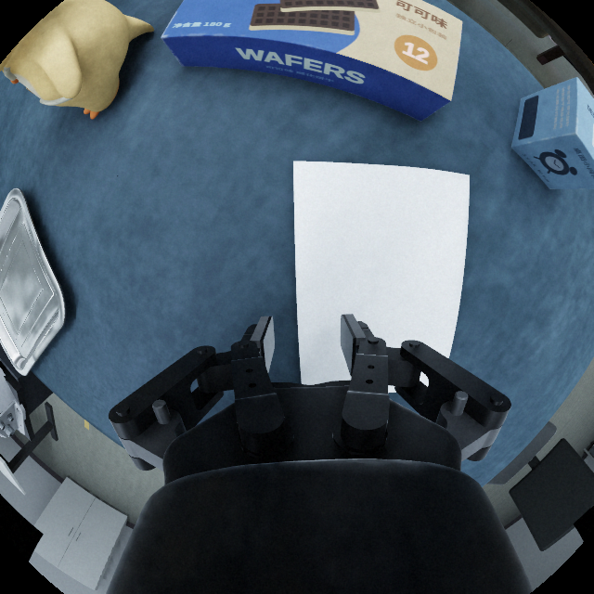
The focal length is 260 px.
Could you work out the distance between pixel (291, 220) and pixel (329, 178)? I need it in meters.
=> Roughly 0.043 m.
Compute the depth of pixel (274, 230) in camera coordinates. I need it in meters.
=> Roughly 0.191 m.
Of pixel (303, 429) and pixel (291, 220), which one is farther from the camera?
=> Pixel (291, 220).
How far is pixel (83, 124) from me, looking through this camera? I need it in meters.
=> Roughly 0.156 m.
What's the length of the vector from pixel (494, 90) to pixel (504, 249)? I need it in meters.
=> Roughly 0.162 m.
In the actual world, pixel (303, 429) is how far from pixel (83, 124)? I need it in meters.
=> Roughly 0.314 m.
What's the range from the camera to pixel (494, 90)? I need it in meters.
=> Roughly 0.141 m.
